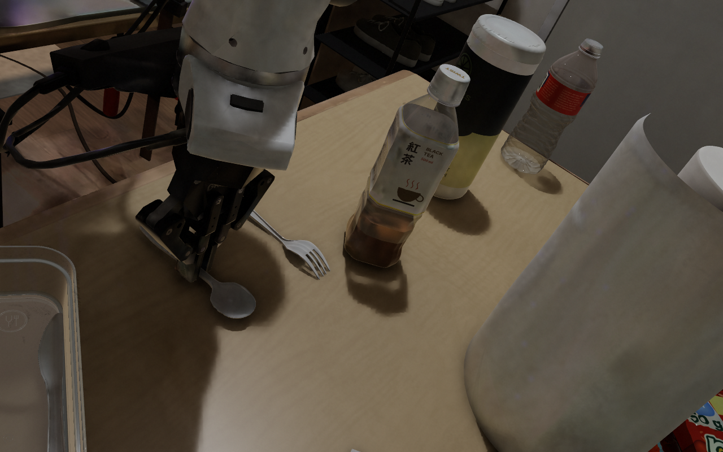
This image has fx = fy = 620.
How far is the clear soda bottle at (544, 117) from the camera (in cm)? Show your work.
Physical size ≈ 18.4 cm
Opposite edges: (513, 168), (586, 52)
Apparent size = √((586 − 513)² + (168 − 52)²) = 137 px
Depth = focal length × physical size ÷ apparent size = 620 × 18.4 ÷ 137 = 83.3 cm
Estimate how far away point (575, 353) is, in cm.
45.5
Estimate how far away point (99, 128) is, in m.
1.864
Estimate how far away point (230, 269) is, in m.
0.578
